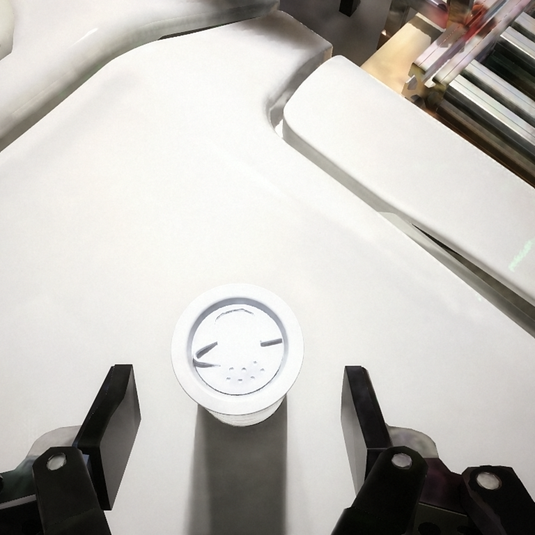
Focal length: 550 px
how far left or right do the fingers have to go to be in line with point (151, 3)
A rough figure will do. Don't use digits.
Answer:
Left six centimetres
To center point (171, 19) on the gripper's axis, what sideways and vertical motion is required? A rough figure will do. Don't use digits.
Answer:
Left five centimetres, then up eleven centimetres
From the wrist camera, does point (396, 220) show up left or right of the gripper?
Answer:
Right
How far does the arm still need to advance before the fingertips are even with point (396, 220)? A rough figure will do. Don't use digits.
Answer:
Seventeen centimetres
